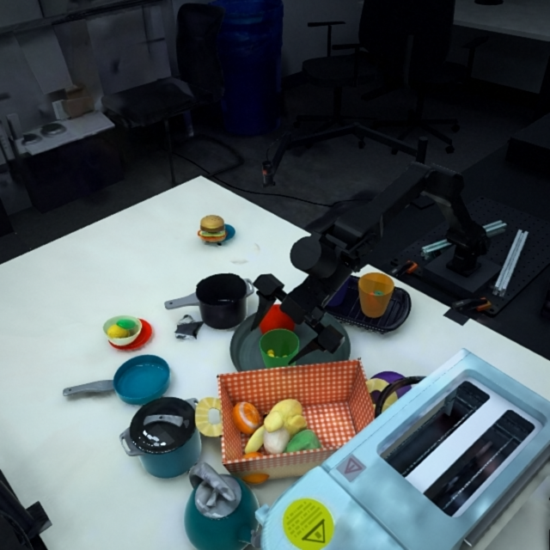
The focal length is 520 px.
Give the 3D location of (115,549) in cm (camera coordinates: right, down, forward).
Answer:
(-24.7, 42.5, 80.6)

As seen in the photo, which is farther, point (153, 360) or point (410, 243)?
point (410, 243)

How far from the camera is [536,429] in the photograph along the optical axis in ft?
2.398

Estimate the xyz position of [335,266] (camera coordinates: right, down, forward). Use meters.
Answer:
(0.099, -0.013, 0.855)

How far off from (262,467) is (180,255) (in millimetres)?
708

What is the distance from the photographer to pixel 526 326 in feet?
3.949

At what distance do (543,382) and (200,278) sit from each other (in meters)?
0.800

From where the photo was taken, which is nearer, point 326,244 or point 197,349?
point 326,244

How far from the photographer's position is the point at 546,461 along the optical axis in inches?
27.43

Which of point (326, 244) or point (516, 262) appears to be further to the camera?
point (516, 262)

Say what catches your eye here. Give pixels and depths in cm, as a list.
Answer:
- toy hamburger (211,225): 138.5 cm
- black pot (229,293): 123.7 cm
- banana plush toy (278,431): 88.4 cm
- teal kettle (240,529): 77.3 cm
- teal frying pan (148,385): 105.4 cm

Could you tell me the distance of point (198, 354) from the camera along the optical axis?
111.7 cm

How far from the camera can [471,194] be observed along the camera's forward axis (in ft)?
5.440

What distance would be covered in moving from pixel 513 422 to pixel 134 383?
27.60 inches

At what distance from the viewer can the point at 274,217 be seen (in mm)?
1529

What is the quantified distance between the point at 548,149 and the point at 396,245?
26.25 inches

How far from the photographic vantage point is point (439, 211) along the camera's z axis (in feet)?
5.219

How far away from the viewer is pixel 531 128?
70.97 inches
